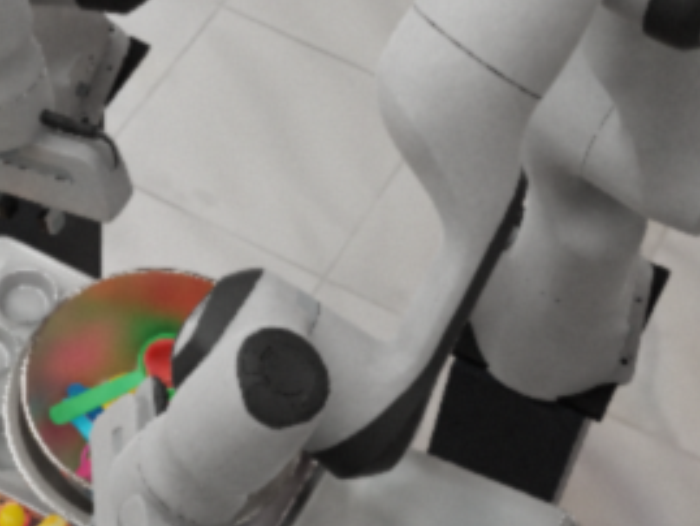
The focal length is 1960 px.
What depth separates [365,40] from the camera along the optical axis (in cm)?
319.5

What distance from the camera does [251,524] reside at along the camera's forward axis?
5.726ft

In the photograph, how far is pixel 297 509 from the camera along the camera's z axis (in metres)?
1.74

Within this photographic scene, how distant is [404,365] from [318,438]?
79 millimetres

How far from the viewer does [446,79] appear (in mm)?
1301

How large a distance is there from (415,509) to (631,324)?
0.38m

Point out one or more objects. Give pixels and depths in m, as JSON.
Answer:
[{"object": "green measuring cup", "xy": [128, 384], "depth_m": 1.714}]

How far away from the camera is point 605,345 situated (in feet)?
6.18

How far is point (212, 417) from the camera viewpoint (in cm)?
128.6

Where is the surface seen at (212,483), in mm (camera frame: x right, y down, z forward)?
(-92, 147, 1313)

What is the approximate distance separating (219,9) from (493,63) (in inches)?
76.80

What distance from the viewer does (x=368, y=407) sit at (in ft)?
4.51

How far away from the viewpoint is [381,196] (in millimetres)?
3003

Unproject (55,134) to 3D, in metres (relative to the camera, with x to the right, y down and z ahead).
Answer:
(-0.224, -0.098, 1.490)

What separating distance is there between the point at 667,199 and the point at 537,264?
195 mm
